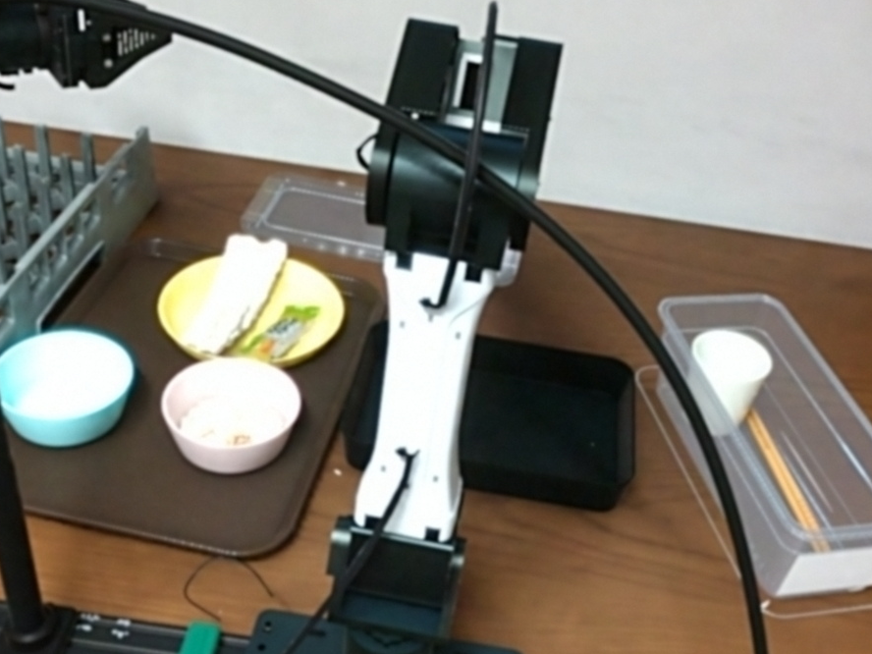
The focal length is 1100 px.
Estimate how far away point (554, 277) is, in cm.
128.3
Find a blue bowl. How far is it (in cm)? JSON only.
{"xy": [88, 382], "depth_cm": 103.5}
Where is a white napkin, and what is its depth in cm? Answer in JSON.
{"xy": [210, 330], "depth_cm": 106.5}
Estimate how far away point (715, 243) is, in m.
1.386
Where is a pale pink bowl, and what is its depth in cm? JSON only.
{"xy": [218, 375], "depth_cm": 102.3}
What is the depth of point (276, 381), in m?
1.018
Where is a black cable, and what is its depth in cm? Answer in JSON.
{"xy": [755, 603], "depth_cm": 60.2}
